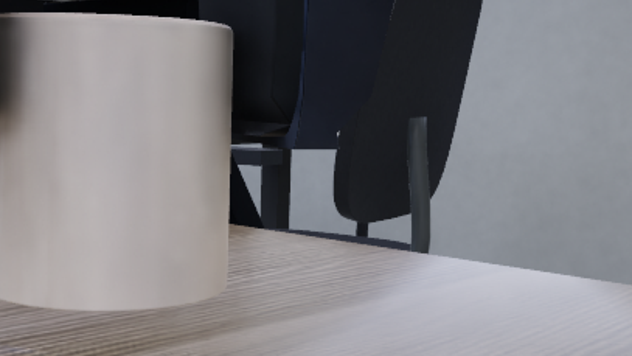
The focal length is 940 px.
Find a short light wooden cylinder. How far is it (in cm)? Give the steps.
Pixel: (70, 167)
Opposite edges: (98, 312), (106, 14)
Apparent span = sqrt((106 - 98)^2 + (312 - 14)^2) = 298 px
Physical span ≈ 3.0 cm
Distance from the camera = focal length * physical span / apparent span = 940 * 3.0 / 298 = 9.5 cm
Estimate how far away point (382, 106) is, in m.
1.614
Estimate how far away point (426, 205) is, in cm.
174.0
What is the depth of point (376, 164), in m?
1.660
